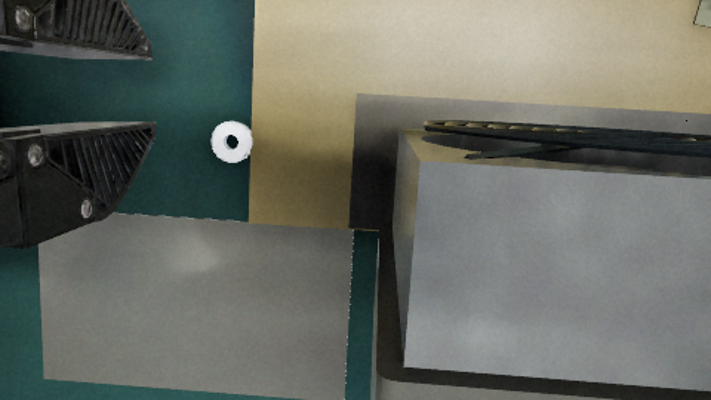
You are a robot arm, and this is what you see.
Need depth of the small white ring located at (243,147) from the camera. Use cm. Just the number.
22.4
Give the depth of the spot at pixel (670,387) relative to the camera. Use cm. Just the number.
10.6
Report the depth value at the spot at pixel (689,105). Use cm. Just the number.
21.7
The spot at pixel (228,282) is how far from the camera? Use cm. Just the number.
23.9
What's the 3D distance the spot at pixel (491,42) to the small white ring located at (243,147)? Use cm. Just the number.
10.1
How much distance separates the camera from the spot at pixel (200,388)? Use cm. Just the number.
24.7
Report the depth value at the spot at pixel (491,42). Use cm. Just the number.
21.6
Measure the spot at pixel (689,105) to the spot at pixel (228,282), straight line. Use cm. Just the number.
18.9
